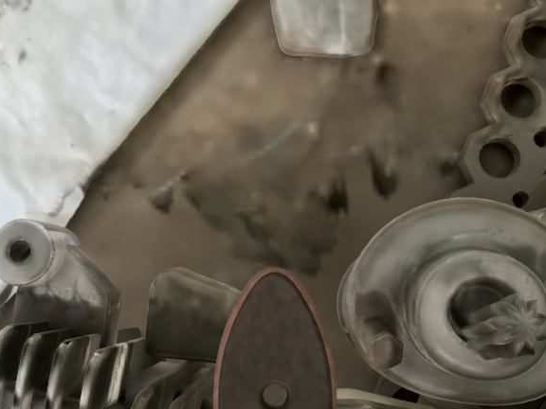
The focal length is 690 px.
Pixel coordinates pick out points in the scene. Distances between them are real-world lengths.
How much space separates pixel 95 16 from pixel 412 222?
0.32m

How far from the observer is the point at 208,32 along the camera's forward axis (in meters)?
0.43

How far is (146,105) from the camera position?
42.6cm

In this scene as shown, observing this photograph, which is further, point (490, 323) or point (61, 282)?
point (61, 282)

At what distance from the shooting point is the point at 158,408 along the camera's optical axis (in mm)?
204

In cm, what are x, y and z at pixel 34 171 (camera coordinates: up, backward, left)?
(2.0, -42.6, 14.8)

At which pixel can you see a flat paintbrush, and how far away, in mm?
(298, 358), 169 mm

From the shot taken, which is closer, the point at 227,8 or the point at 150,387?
the point at 150,387

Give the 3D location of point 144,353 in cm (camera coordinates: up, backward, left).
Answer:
(-5.6, -26.1, 4.9)

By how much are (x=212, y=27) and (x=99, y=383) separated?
27.7 cm

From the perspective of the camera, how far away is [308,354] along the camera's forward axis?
0.554ft

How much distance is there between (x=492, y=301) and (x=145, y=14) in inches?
12.86

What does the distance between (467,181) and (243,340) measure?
28.2 cm

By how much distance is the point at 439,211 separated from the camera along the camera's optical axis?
18.3 centimetres

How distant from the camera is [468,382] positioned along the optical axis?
187 millimetres

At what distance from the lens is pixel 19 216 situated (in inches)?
16.62

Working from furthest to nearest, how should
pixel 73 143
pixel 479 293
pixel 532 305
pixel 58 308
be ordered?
pixel 73 143
pixel 58 308
pixel 479 293
pixel 532 305

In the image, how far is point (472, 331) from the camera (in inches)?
6.05
